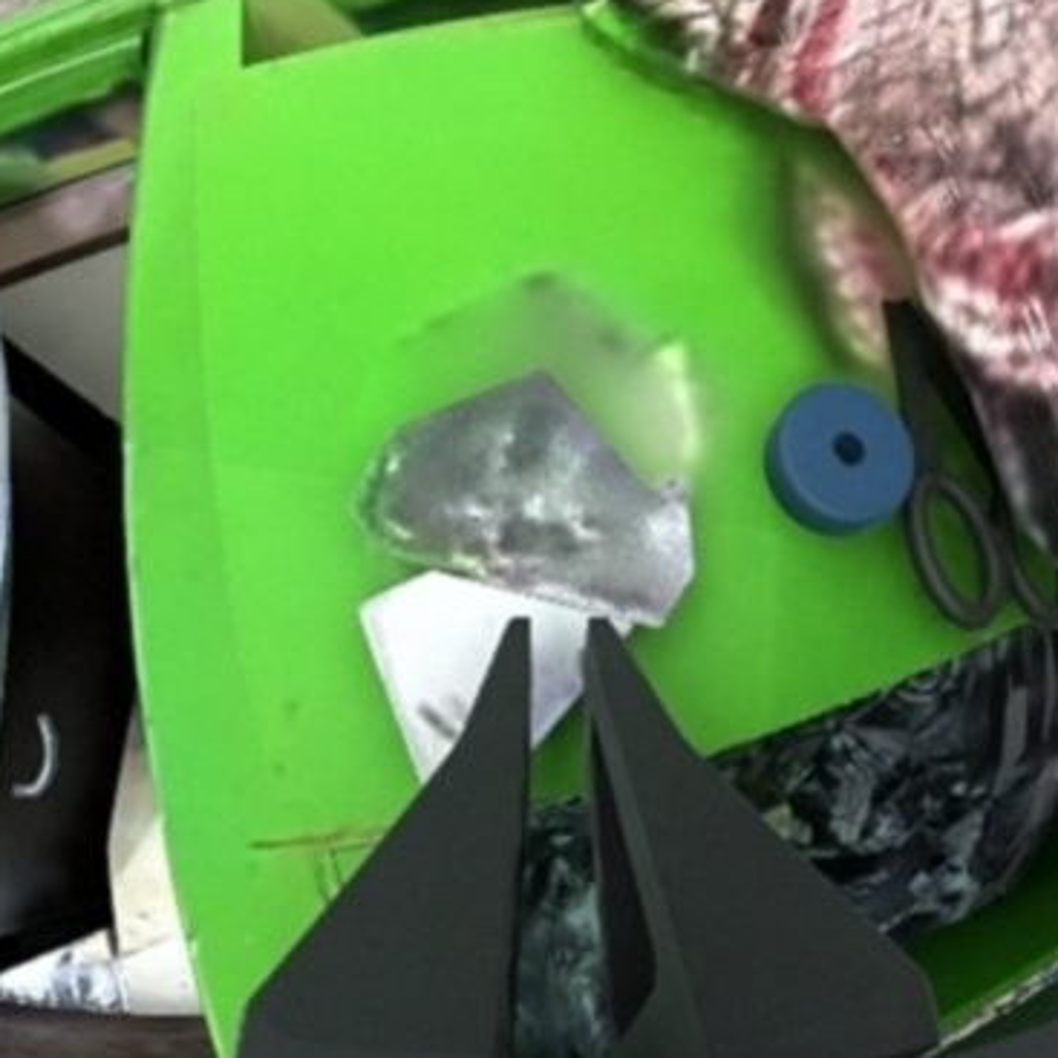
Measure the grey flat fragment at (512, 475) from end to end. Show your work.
True span ≈ 6.2 cm
Endpoints: (383, 440), (688, 524)
Span in the image = sqrt((688 - 383)^2 + (524 - 440)^2) = 316 px
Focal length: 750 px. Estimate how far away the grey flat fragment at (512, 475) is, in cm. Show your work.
Distance = focal length * true span / span in the image = 750 * 6.2 / 316 = 14.7 cm
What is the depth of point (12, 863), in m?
0.16
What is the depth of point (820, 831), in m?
0.19
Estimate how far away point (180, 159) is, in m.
0.19
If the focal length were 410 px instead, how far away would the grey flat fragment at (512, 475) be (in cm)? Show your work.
Distance = focal length * true span / span in the image = 410 * 6.2 / 316 = 8.0 cm
